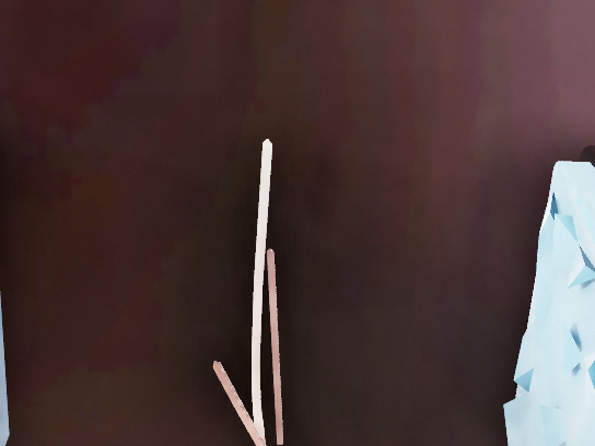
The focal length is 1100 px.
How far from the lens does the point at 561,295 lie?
7.0cm

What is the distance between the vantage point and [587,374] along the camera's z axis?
6.2 cm

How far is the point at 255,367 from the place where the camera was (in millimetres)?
96

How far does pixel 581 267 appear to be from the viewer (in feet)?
0.210

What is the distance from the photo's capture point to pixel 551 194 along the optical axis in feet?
0.239
